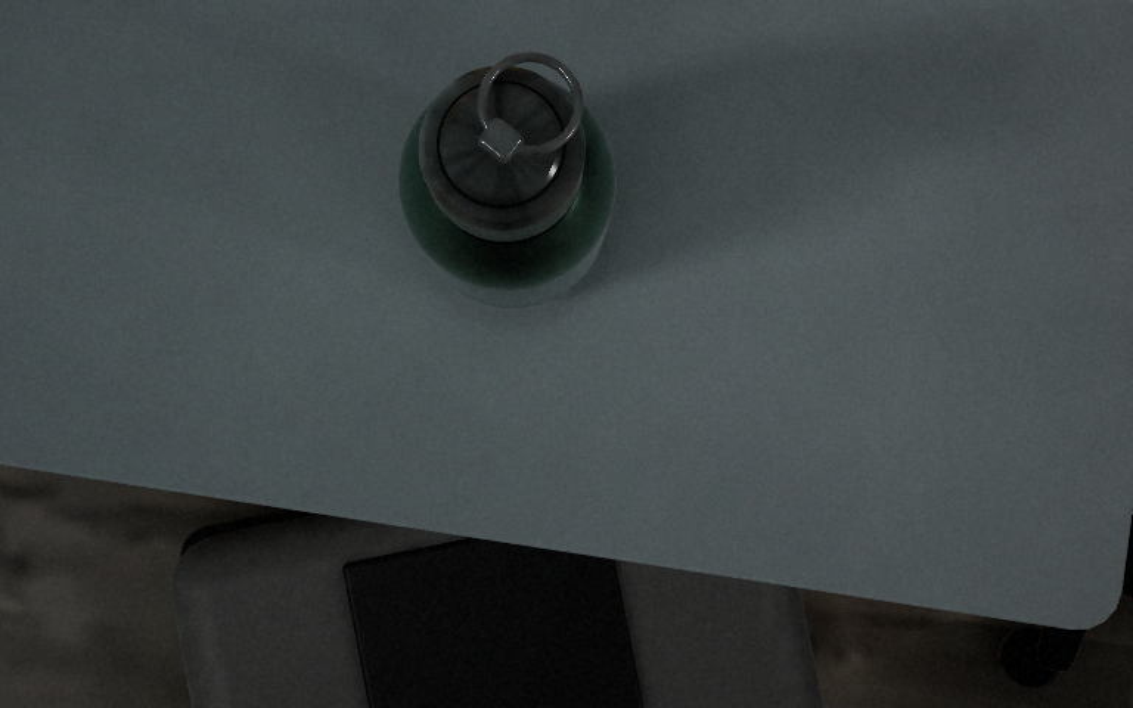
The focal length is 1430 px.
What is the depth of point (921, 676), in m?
1.266
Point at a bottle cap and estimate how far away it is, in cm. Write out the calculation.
Position in the image: (491, 185)
Opposite edges: (502, 59), (502, 241)
Apparent size = 241 - 59 = 182 px
Actual size: about 5.0 cm
Depth = focal length * actual size / apparent size = 1430 * 5.0 / 182 = 39.3 cm
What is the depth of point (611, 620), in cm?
105.8
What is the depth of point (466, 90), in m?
0.375
